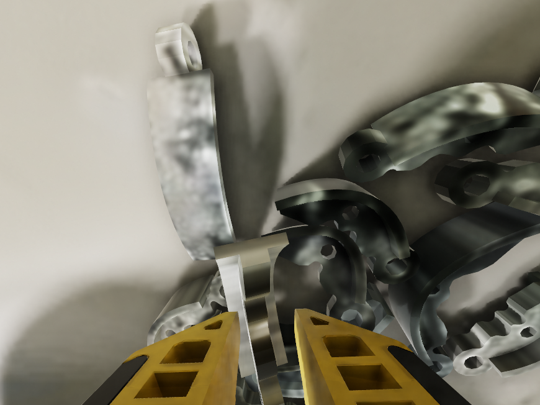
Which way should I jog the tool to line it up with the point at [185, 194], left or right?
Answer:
Left.
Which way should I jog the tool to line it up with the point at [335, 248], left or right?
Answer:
Right.
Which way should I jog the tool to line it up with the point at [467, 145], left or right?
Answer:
Right.
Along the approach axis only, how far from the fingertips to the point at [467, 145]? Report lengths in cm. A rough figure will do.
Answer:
1 cm.
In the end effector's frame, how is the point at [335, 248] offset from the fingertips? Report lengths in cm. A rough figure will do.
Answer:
Right 3 cm / up 3 cm / forward 1 cm.
